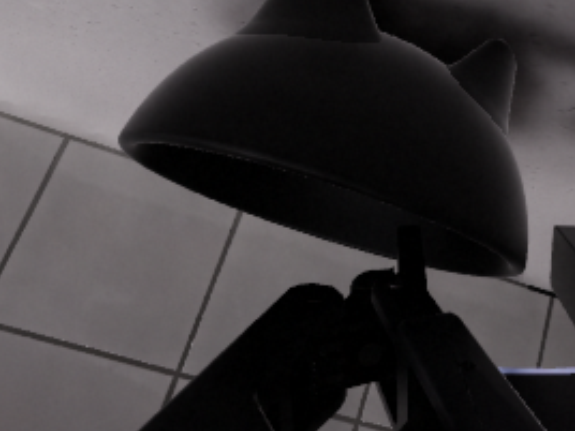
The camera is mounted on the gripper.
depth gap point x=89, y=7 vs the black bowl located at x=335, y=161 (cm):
13.4
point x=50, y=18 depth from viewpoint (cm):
27.1
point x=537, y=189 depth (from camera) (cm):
25.8
